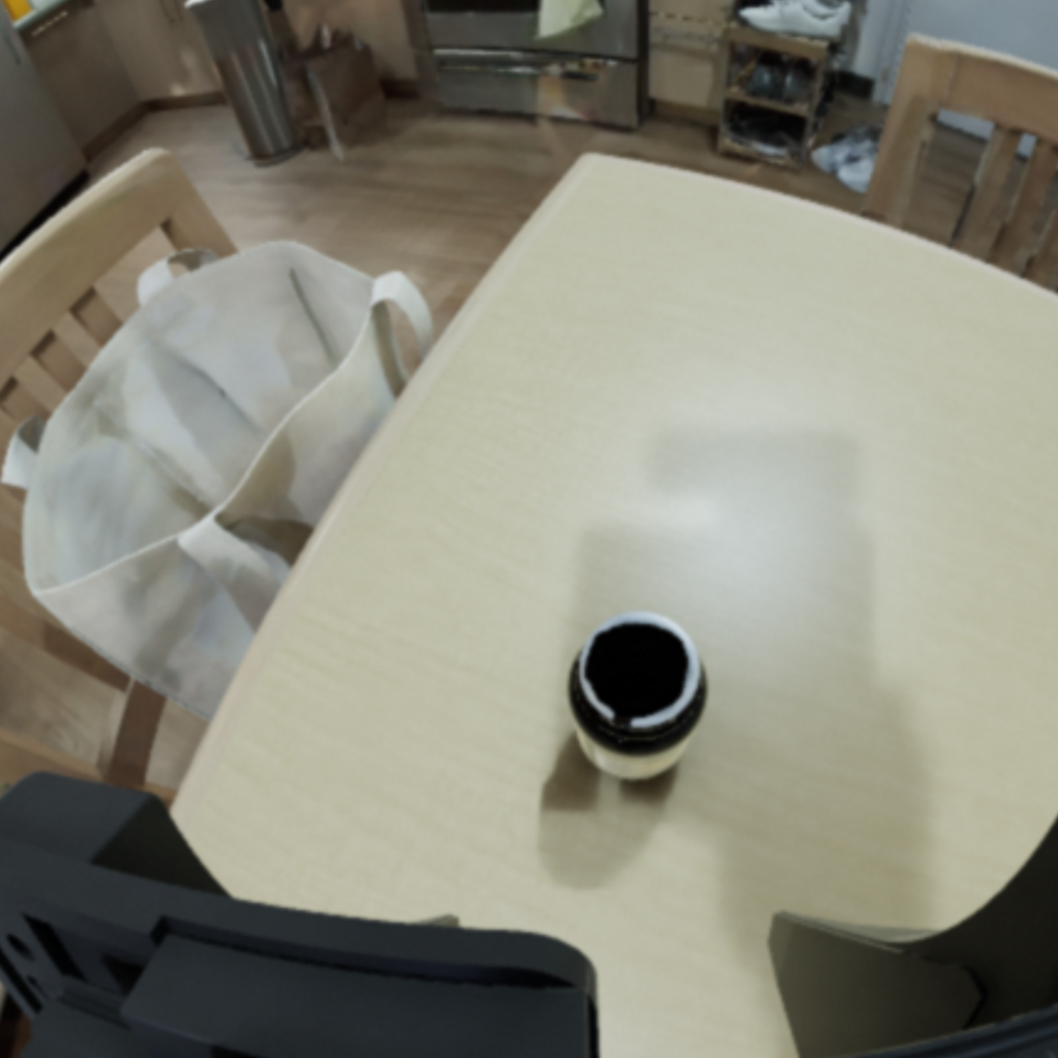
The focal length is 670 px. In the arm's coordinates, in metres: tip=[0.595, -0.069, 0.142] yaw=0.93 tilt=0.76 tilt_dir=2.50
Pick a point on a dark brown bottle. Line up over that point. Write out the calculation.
Dark brown bottle: pixel (654, 706)
Going straight down, the gripper lands at: (616, 903)
Offset right in the image ≈ 0.017 m
Offset up in the image ≈ 0.081 m
Image right, in the arm's axes = (cos(yaw), sin(yaw)) = (cos(0.93), sin(0.93)) = (0.598, 0.802)
Image up, in the arm's axes = (-sin(yaw), cos(yaw)) = (-0.802, 0.598)
Move = offset right × image right + offset up × image up = 0.017 × (0.598, 0.802) + 0.081 × (-0.802, 0.598) = (-0.055, 0.062) m
Target = tip + move = (0.595, -0.069) + (-0.055, 0.062) = (0.540, -0.007) m
Distance to move = √((-0.055)² + 0.062²) = 0.083 m
Already lined up (within 0.02 m)? 0.083 ≥ 0.02, so no
